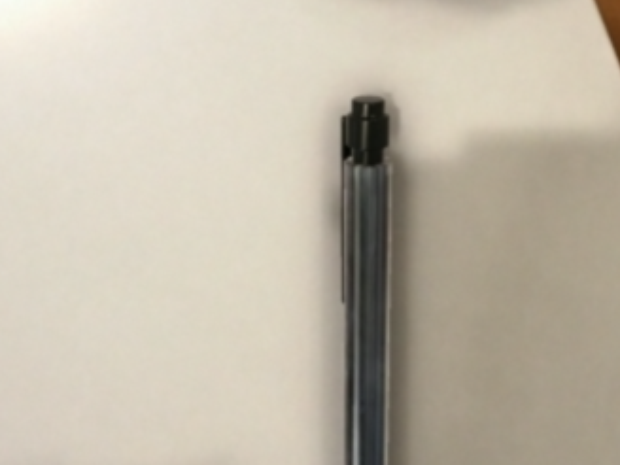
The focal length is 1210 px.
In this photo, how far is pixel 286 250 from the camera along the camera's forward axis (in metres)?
0.24

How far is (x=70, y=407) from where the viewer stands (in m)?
0.25

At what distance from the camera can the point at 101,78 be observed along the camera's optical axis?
0.751 feet

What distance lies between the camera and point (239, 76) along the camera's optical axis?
22.8 cm

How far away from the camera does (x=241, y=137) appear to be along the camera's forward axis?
232 millimetres

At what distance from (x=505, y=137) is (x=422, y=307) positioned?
1.51 inches

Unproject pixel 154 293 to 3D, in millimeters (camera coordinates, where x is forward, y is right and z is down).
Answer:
(243, -31, 12)

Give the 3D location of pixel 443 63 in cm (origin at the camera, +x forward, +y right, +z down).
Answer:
(22.6, 2.5, -3.2)

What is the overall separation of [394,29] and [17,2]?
7.0 cm

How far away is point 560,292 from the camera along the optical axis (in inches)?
9.45

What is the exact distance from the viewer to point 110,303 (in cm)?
24.4

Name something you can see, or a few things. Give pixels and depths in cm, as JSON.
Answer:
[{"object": "mechanical pencil", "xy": [369, 120], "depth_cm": 22.1}]

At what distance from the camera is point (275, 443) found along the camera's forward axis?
253mm

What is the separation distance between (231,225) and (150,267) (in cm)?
1.8

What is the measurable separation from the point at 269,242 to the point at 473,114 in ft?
0.15
